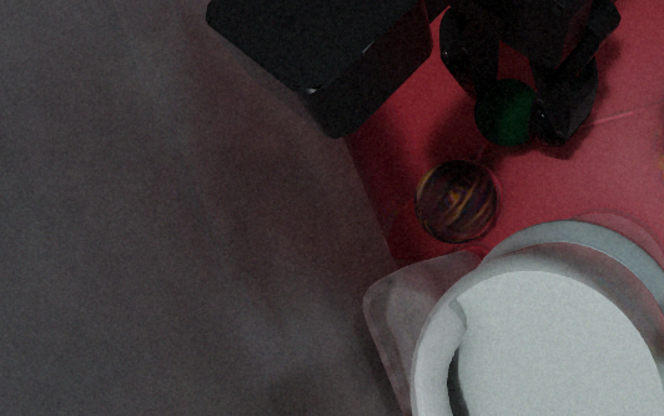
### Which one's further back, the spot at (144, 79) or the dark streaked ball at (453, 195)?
dark streaked ball at (453, 195)

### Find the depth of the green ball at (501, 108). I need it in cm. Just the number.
32.7

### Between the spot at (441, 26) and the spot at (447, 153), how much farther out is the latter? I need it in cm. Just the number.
11.9

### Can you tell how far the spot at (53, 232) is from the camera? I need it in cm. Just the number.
20.8

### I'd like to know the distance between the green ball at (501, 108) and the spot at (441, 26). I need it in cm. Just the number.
6.3

